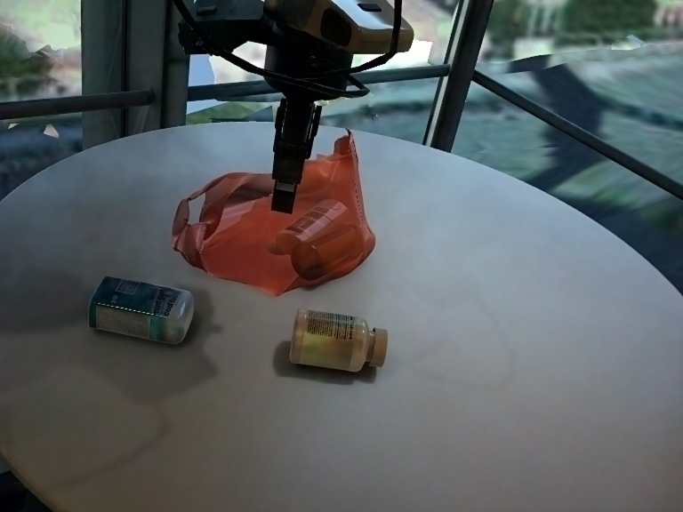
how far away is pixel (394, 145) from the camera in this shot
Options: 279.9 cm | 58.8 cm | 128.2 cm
128.2 cm
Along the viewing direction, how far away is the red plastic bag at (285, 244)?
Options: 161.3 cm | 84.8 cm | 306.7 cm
84.8 cm
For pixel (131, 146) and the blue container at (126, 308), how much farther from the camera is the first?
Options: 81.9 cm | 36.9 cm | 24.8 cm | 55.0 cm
36.9 cm
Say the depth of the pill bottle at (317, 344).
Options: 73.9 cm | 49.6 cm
73.9 cm
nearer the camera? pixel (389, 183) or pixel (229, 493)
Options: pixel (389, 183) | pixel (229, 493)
pixel (229, 493)
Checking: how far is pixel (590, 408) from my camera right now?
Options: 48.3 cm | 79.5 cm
79.5 cm
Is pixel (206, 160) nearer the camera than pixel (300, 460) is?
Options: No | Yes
No
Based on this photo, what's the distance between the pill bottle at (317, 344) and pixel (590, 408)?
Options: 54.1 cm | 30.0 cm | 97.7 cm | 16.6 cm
30.0 cm
